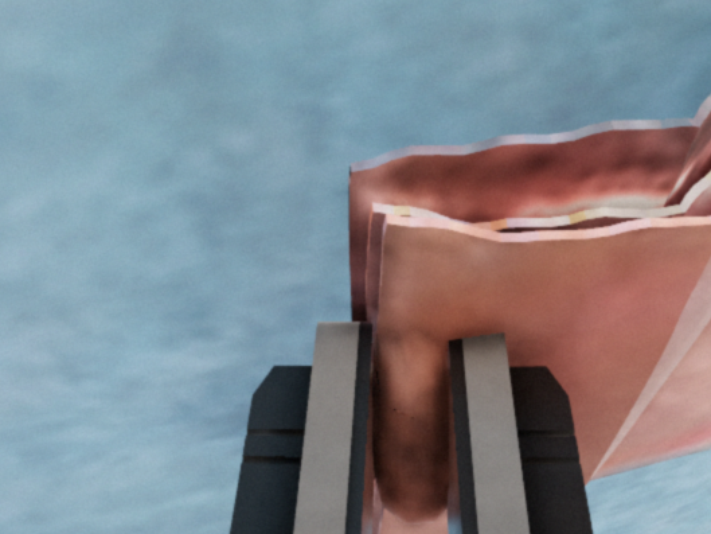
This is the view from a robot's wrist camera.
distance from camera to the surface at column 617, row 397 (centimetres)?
about 16.1 cm
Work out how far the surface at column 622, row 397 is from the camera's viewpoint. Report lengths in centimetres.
about 16.1 cm
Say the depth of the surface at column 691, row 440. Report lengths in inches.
about 11.1 in
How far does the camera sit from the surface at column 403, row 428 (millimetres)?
about 137 mm
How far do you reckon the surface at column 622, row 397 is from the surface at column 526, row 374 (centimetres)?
about 2.7 cm
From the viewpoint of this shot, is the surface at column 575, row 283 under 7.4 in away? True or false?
true
